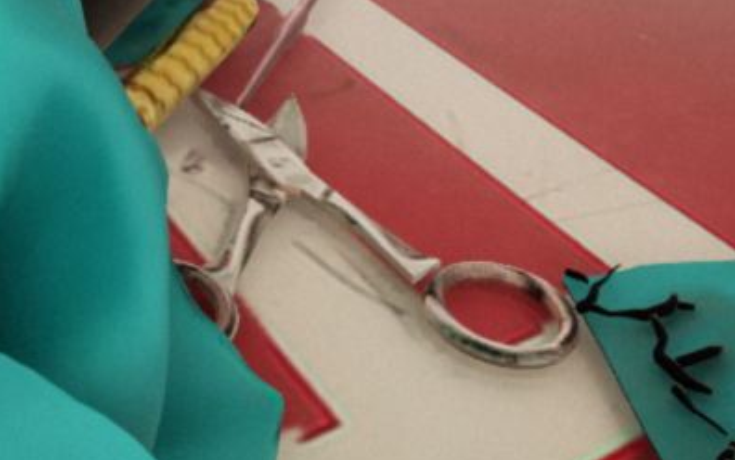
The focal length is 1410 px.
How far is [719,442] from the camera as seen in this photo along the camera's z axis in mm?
167

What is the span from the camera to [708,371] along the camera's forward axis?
0.588 ft

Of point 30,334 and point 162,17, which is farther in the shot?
point 162,17

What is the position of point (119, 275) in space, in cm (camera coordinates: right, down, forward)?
(-2.1, 0.4, 11.8)

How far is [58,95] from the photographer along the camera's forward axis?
0.377 feet

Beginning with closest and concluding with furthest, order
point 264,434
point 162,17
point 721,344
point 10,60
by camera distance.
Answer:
point 10,60
point 264,434
point 721,344
point 162,17

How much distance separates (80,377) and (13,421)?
0.070ft

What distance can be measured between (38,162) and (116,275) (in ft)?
0.04

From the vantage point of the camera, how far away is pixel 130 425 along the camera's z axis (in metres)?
0.12

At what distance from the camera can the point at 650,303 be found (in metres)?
0.19

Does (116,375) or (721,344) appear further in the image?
(721,344)

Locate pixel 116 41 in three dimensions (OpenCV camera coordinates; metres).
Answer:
(-0.044, -0.033, 0.245)

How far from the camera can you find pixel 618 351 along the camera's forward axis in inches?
7.19

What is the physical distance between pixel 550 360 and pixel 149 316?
0.253 feet

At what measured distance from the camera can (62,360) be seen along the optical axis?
0.373ft

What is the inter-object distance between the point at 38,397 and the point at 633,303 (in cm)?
11.5

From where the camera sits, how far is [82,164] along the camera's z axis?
4.66 inches
